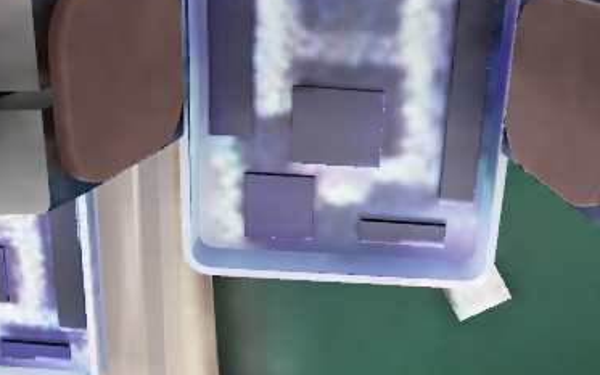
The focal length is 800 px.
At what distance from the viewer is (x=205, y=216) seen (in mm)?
171

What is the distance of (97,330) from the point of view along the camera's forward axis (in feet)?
0.704

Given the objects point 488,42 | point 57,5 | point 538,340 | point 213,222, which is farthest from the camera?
point 538,340

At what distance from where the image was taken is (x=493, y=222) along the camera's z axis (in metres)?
0.159

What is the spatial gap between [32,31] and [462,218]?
0.317 ft

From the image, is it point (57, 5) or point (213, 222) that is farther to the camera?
point (213, 222)

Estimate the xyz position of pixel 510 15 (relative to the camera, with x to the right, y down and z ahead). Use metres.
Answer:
(0.040, -0.032, 0.146)

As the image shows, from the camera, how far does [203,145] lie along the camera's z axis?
0.540ft

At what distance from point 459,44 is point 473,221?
39mm

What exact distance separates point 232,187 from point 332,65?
0.110 ft

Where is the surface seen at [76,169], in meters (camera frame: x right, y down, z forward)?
(-0.031, -0.003, 0.116)

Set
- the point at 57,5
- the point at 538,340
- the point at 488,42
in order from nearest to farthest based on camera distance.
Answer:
the point at 57,5 < the point at 488,42 < the point at 538,340

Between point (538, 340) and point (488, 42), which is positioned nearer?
point (488, 42)

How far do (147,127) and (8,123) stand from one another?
0.082 feet

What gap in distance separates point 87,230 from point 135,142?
0.080 meters

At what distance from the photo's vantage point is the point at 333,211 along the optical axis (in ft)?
0.554

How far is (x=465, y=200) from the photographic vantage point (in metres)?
0.164

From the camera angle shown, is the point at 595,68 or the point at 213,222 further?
the point at 213,222

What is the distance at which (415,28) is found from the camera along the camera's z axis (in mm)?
152

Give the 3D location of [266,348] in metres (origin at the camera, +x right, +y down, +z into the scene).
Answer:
(-0.010, 0.049, 0.244)

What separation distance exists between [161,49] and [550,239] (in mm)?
137

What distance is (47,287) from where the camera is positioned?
0.713ft

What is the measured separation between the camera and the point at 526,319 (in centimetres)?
23.3
